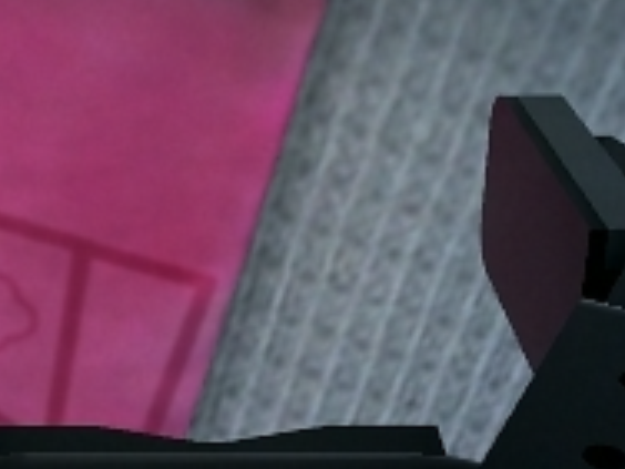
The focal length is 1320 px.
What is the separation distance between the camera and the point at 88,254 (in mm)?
257

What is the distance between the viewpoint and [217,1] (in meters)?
0.234

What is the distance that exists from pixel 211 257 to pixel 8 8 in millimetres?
64

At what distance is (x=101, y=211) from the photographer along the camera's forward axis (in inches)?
9.93

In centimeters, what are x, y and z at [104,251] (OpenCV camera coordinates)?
(-4.1, 0.3, 25.7)

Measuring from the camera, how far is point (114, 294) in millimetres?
262

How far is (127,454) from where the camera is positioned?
3.45 inches

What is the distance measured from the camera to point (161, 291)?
0.263 meters

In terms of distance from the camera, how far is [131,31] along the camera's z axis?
0.236 meters

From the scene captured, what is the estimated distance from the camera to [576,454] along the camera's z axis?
0.260 ft

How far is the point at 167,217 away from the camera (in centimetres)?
25.4

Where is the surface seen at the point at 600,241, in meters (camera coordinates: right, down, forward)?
(0.025, 0.000, 0.120)

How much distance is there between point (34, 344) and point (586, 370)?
195 mm

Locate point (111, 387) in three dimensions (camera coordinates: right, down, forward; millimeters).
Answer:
(-42, 32, 275)
